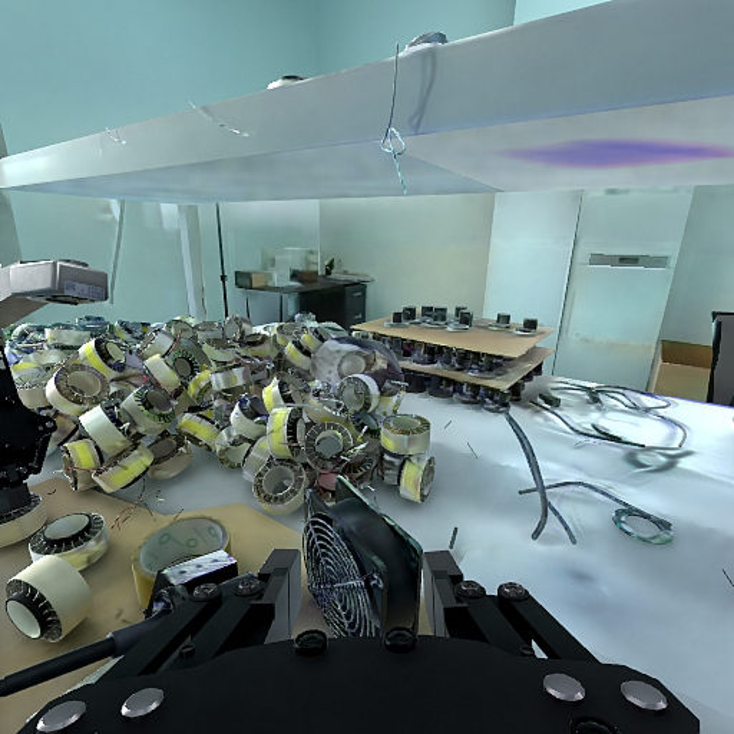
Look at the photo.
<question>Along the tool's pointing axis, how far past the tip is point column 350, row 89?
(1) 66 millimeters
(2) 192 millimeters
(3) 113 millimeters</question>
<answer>2</answer>
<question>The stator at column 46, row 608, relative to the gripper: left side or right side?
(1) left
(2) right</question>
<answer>1</answer>
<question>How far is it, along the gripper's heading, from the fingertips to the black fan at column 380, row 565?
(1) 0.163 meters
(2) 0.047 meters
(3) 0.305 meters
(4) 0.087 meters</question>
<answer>1</answer>
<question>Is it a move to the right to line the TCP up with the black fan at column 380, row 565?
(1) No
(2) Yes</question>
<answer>2</answer>
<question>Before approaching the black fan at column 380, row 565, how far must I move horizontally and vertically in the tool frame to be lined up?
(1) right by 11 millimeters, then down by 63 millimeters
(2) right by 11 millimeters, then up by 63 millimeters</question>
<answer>1</answer>
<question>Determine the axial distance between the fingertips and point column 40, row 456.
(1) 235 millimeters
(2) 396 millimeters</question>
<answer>1</answer>
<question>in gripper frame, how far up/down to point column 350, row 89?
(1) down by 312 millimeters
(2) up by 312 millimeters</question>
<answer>2</answer>
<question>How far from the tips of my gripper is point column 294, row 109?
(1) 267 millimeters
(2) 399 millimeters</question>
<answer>2</answer>
